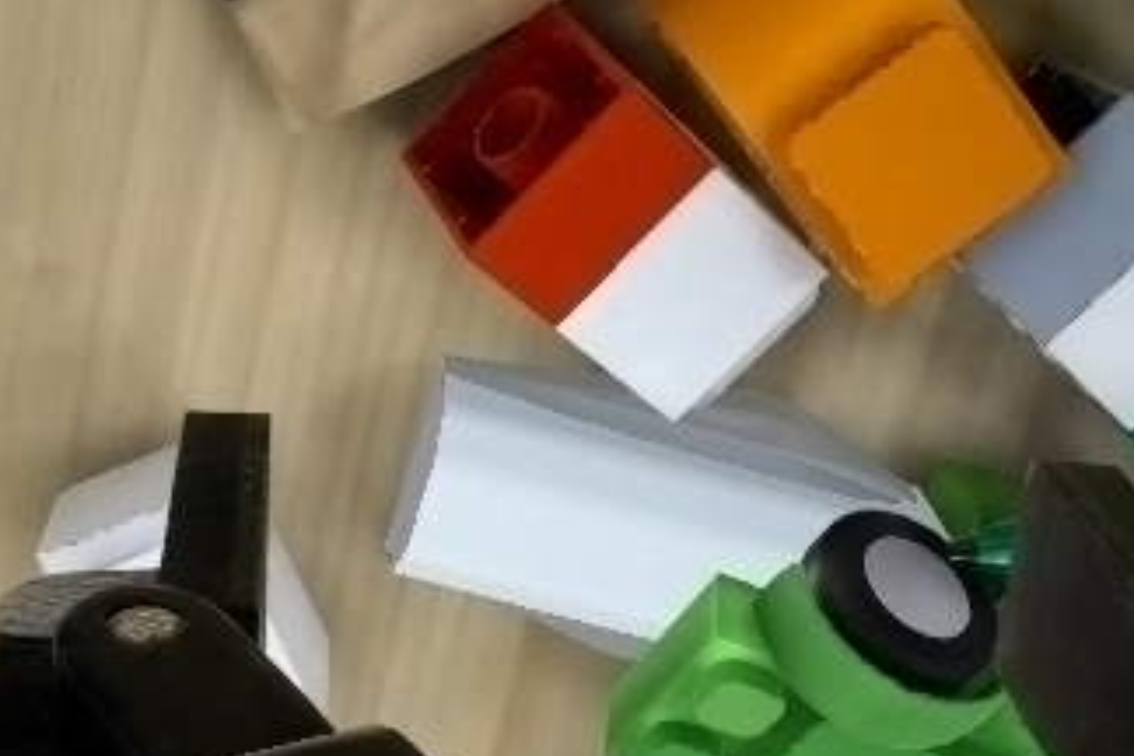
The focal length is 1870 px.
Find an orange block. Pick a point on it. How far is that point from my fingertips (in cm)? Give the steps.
Where the fingertips would meet: pixel (636, 508), depth: about 17.3 cm
Orange block: pixel (873, 15), depth: about 24.4 cm
Ahead = object depth - fingertip depth = 24.4 - 17.3 = 7.1 cm
Right of the fingertips: about 4.2 cm
Down from the fingertips: about -5.8 cm
Total distance = sqrt(ahead^2 + right^2 + down^2) = sqrt(7.1^2 + 4.2^2 + (-5.8)^2) = 10.1 cm
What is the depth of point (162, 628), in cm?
11.8
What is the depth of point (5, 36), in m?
0.283
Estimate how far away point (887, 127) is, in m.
0.243
